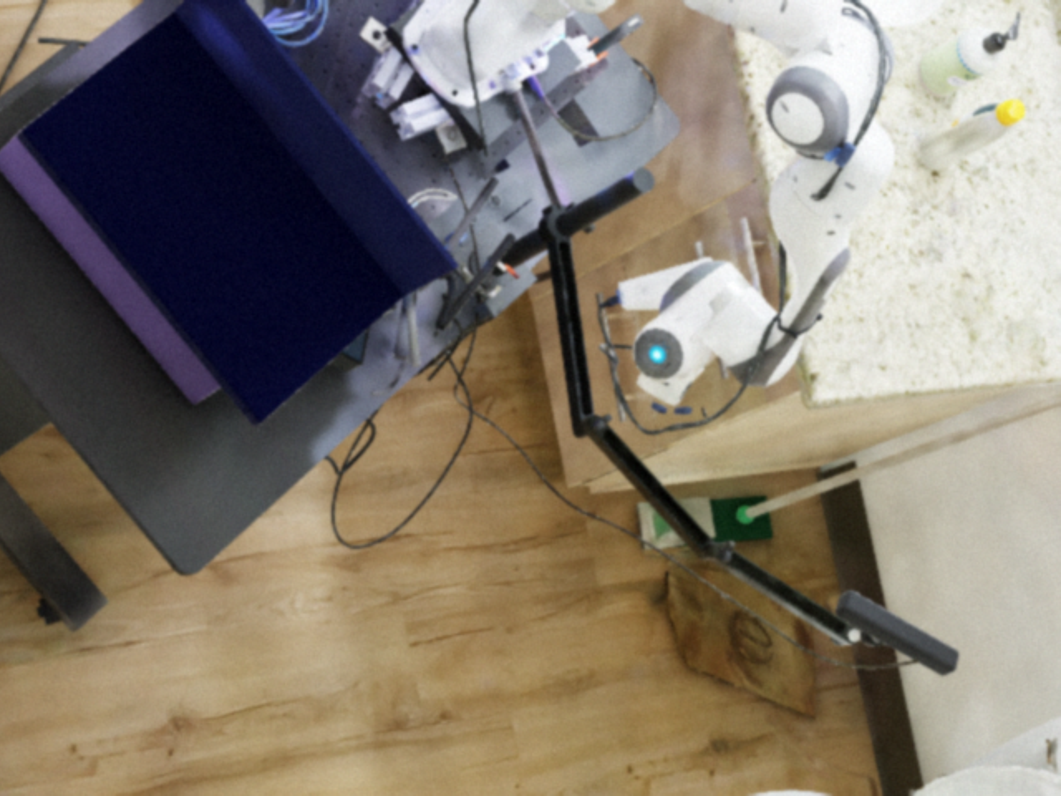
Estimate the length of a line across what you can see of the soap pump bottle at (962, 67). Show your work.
True span: about 6.7 cm
Opposite edges: (948, 40), (971, 82)
Span in pixels = sqrt((971 - 948)^2 + (82 - 40)^2) = 48 px
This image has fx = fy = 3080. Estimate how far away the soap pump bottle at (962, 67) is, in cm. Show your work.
Depth = focal length * true span / span in pixels = 3080 * 6.7 / 48 = 429.9 cm
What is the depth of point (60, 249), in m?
3.846
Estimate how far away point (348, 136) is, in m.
3.659
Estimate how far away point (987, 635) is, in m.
4.792
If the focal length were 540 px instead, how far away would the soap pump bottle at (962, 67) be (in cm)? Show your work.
Depth = focal length * true span / span in pixels = 540 * 6.7 / 48 = 75.4 cm
